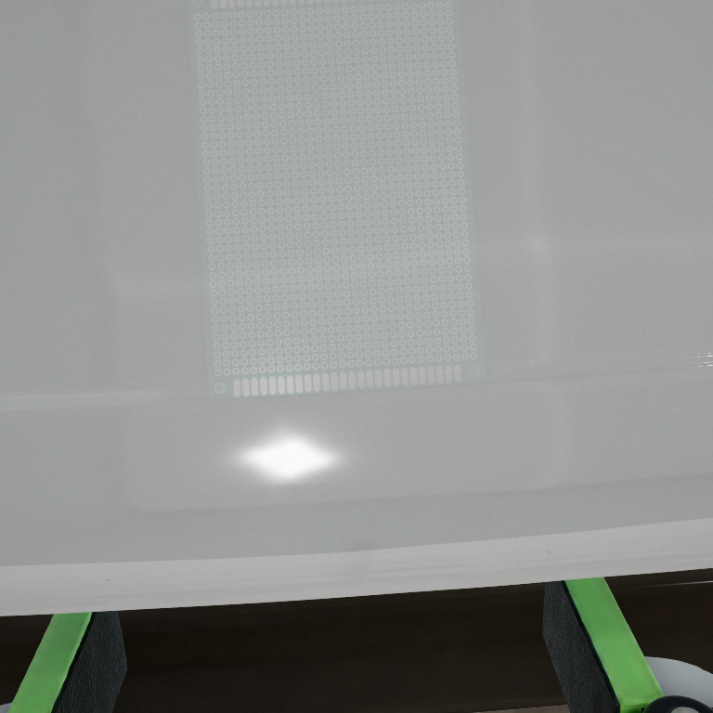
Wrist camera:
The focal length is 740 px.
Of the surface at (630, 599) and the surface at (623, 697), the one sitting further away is the surface at (630, 599).
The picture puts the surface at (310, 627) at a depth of 8.1 inches.
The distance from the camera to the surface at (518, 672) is 7.5 inches.
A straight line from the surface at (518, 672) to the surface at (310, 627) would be 2.3 inches long.
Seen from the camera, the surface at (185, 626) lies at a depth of 8.2 inches.
